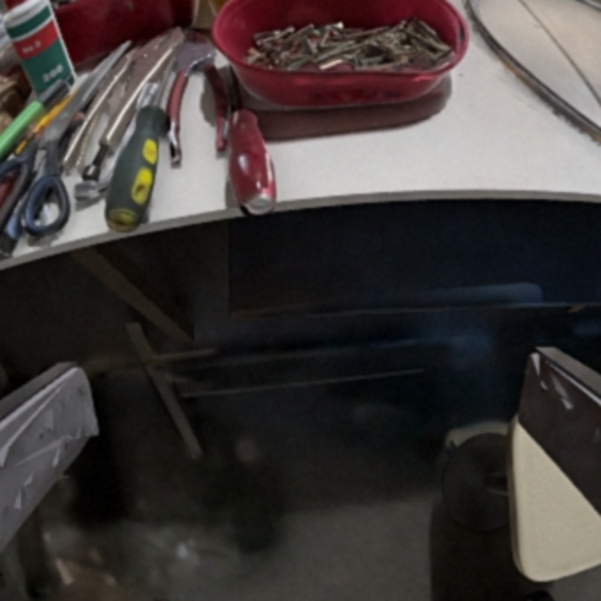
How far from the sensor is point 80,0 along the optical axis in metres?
0.288

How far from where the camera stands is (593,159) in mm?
287

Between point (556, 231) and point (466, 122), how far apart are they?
20.41 inches

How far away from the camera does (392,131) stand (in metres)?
0.296

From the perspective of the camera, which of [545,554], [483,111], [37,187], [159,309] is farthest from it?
[159,309]

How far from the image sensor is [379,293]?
643mm

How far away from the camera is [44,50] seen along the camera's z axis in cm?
28.8

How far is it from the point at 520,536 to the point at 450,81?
60.9cm

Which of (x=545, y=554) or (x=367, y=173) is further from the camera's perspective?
(x=545, y=554)

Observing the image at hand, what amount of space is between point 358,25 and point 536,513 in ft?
2.249

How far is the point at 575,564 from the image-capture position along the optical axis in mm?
442

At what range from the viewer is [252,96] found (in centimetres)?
31.8

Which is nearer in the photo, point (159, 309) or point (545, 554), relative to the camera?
point (545, 554)

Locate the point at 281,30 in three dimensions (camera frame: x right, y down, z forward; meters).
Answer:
(-0.019, -0.256, 0.325)

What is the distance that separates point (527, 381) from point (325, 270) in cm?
59.9

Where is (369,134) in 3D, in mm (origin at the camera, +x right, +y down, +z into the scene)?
(52, -130, 295)

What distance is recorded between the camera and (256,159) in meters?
0.252
